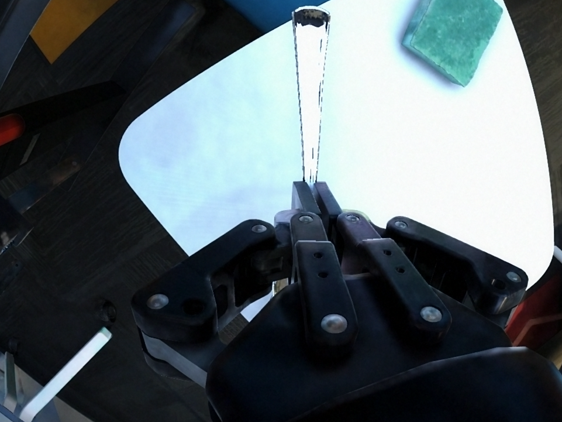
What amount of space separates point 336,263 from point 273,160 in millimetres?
174

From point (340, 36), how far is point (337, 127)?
0.069 m

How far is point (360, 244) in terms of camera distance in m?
0.106

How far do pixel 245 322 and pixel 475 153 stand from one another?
1025 mm

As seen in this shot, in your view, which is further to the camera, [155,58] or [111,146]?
[111,146]

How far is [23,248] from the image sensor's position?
940 millimetres

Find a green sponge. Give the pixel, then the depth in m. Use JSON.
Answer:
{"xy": [453, 28], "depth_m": 0.206}

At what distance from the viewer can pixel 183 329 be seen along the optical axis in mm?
78

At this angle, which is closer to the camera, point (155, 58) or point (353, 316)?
point (353, 316)

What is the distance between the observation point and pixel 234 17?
0.732 metres

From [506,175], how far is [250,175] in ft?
0.817

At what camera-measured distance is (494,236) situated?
0.317m

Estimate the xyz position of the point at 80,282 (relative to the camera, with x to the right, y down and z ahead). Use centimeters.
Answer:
(-69.1, 25.6, 101.9)

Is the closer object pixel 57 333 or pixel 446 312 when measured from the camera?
pixel 446 312

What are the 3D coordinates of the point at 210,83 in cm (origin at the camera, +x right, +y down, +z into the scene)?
(-5.0, -9.1, 22.8)

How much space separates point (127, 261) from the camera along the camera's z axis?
99.8 cm

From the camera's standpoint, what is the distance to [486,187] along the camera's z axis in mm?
289

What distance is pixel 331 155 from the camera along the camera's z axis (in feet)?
0.857
